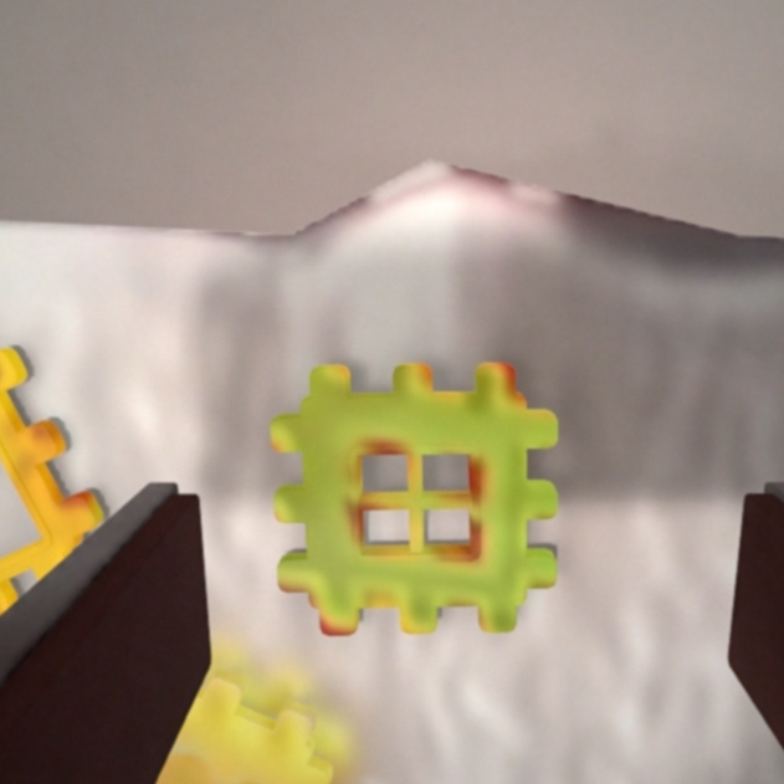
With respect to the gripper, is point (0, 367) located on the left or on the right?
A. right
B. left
B.
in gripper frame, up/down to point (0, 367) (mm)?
15 mm up
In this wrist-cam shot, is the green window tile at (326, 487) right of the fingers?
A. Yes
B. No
B.
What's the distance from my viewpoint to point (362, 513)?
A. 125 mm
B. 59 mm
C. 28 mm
A.
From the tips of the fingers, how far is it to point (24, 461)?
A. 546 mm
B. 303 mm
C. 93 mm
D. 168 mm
C.
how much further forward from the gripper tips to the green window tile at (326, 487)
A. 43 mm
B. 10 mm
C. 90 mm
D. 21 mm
A.
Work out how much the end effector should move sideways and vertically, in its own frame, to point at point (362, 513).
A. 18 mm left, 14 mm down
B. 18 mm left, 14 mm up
A.
